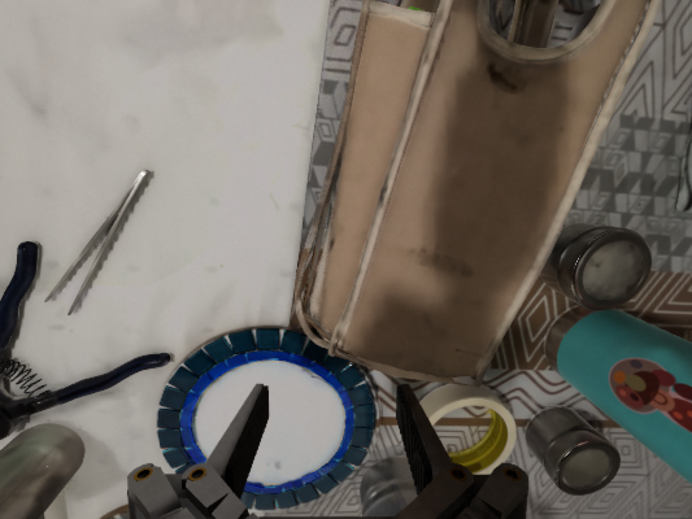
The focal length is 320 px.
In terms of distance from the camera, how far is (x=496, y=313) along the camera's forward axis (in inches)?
8.48

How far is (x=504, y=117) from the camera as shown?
0.636ft

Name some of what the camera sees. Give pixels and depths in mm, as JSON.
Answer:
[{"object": "steel jar", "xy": [568, 437], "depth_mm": 298}, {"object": "beige bag", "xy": [455, 241], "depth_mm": 203}, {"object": "long steel tweezers", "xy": [122, 208], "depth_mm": 235}]

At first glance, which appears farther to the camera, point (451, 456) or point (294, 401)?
point (451, 456)

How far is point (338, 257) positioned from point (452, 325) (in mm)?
90

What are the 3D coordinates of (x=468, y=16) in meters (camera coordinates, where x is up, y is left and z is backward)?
(0.141, -0.071, -0.187)

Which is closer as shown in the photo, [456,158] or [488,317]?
[456,158]

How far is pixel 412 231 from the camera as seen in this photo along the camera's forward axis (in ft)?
0.660

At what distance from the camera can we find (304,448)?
1.015 feet

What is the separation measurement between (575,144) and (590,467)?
0.293 meters

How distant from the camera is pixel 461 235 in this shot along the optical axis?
20.2cm

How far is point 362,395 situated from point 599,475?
0.231m

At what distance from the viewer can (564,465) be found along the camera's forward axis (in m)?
0.293

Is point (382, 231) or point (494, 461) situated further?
point (494, 461)

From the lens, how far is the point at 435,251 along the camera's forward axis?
8.03 inches

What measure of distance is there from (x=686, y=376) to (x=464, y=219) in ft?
0.567

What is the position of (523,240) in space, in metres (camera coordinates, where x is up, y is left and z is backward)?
(0.012, -0.111, -0.202)

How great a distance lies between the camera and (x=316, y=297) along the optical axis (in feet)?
0.775
